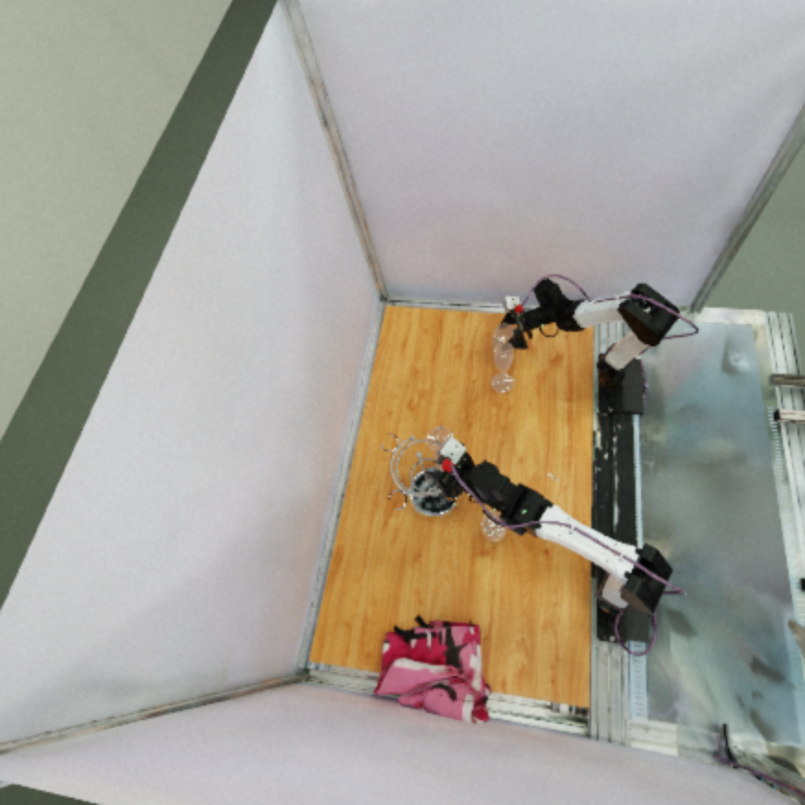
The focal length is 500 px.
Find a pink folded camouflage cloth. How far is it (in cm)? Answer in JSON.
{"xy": [437, 675], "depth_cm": 117.1}
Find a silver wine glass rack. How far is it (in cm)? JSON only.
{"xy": [420, 501], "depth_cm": 141.6}
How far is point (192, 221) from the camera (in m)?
0.743
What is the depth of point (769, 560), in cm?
129.1
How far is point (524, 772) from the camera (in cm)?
75.6
